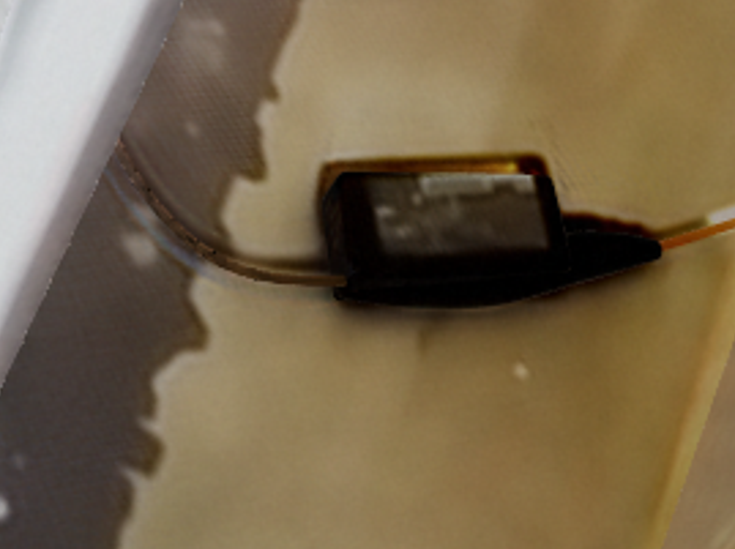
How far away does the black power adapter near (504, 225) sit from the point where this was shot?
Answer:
109.2 centimeters
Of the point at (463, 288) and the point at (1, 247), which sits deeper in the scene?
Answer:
the point at (463, 288)
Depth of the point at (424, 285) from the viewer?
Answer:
107.7 centimeters
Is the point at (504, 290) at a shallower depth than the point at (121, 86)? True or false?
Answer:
false
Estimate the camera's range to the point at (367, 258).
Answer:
106.0 centimeters
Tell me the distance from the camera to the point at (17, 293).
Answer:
58.0 centimeters
